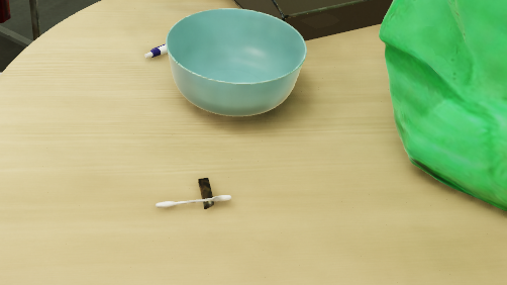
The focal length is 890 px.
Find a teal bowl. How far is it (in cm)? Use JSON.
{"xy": [231, 63], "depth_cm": 115.9}
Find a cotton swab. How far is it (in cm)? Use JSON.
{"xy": [167, 202], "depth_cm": 94.0}
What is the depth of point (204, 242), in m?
0.906
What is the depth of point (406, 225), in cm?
93.5
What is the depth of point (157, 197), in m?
0.956
